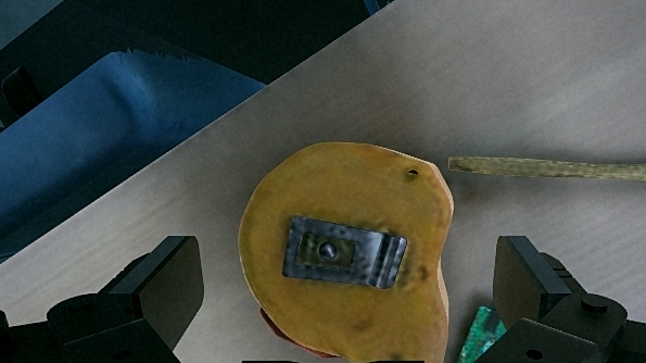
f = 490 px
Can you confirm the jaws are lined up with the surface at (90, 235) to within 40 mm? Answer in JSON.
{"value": false}
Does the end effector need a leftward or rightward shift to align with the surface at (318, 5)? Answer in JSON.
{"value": "left"}
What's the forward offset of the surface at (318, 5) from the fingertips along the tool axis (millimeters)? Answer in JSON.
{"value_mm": 335}
